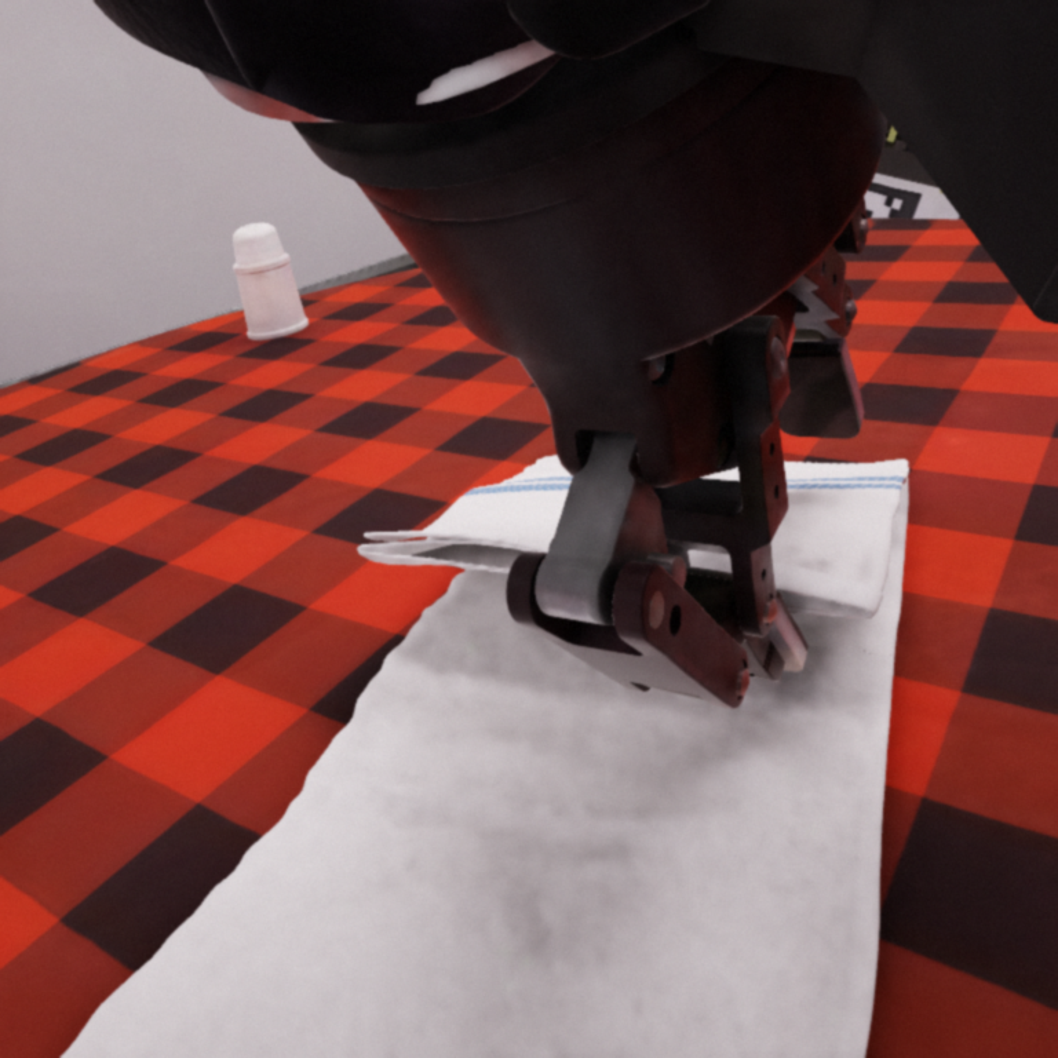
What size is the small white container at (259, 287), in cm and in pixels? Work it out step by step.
True span: about 7.5 cm
Edge pixels: (251, 224), (280, 337)
Span in the image = sqrt((280 - 251)^2 + (337 - 224)^2) = 117 px
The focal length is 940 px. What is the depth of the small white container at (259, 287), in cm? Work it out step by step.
Distance = focal length * true span / span in the image = 940 * 7.5 / 117 = 60.3 cm
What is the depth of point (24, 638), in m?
0.335
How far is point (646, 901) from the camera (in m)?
0.193
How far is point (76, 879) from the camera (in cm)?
22.8
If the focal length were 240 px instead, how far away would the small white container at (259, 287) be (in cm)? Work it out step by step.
Distance = focal length * true span / span in the image = 240 * 7.5 / 117 = 15.4 cm
